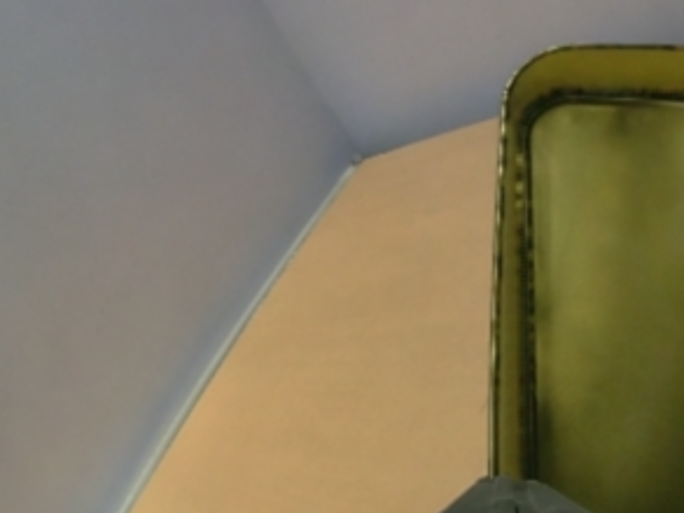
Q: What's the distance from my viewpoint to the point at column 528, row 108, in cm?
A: About 12.5 cm.
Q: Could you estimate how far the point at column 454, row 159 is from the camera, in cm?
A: Roughly 56.3 cm.
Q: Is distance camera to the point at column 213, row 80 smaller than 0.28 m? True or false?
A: false
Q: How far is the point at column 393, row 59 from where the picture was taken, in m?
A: The point at column 393, row 59 sits about 0.655 m away.
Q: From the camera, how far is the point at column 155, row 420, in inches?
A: It's roughly 20.6 in from the lens.
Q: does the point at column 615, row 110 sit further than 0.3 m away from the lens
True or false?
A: false
